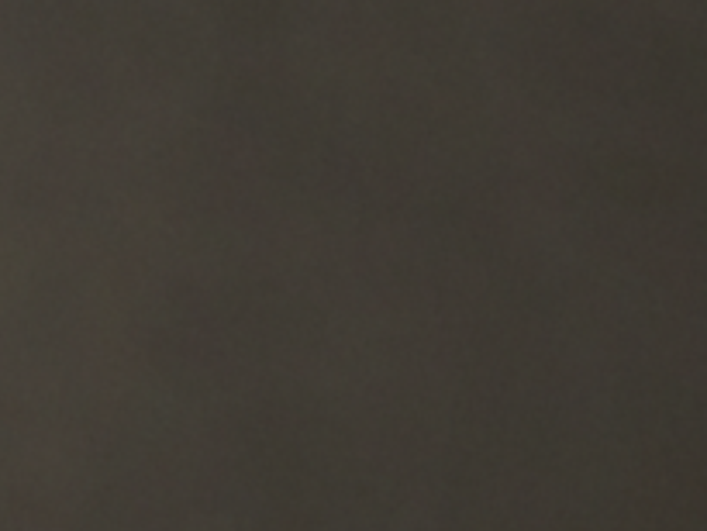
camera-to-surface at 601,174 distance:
17 inches
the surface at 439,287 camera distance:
17 inches
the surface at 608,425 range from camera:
17 inches
